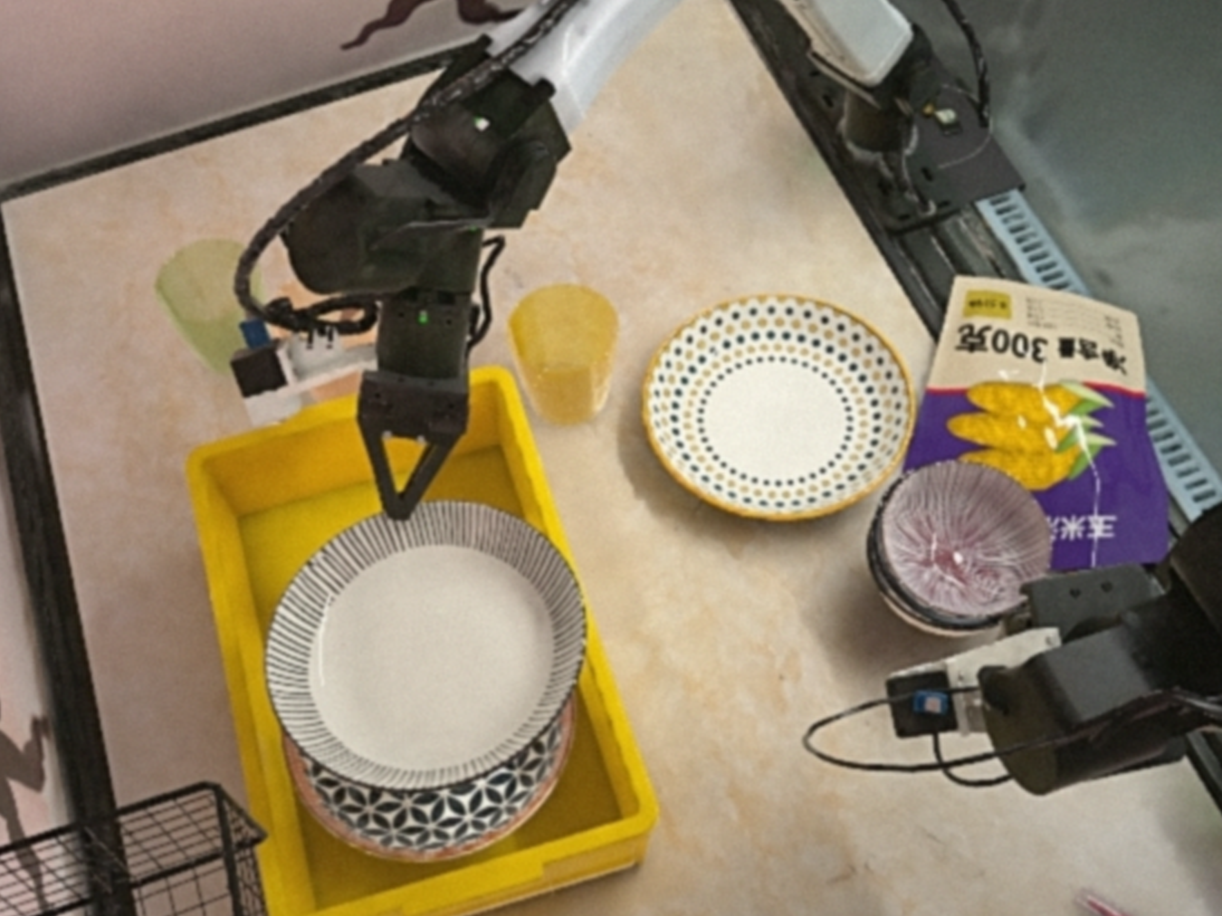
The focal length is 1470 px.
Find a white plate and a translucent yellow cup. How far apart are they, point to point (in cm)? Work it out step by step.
White plate: pixel (476, 675), depth ≈ 91.6 cm
Translucent yellow cup: pixel (552, 334), depth ≈ 115.8 cm
Gap in the image plane ≈ 24.3 cm
Depth gap = 115.8 − 91.6 = 24.2 cm
Straight-line distance = √(gap in the image plane² + depth gap²) = √(24.3² + 24.2²) = 34.3 cm
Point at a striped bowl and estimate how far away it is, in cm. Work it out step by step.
Location: (943, 552)
Edges: (880, 539), (1051, 539)
Size in pixels = 1051 − 880 = 171 px
Actual size ≈ 11.3 cm
Distance = focal length × actual size / size in pixels = 1470 × 11.3 / 171 = 97.1 cm
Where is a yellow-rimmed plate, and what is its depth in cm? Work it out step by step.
Location: (820, 389)
Edges: (641, 407), (915, 407)
Size in pixels = 915 − 641 = 274 px
Actual size ≈ 20.6 cm
Distance = focal length × actual size / size in pixels = 1470 × 20.6 / 274 = 110.5 cm
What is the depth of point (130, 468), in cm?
117.3
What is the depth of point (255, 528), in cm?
112.8
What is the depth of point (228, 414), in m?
1.191
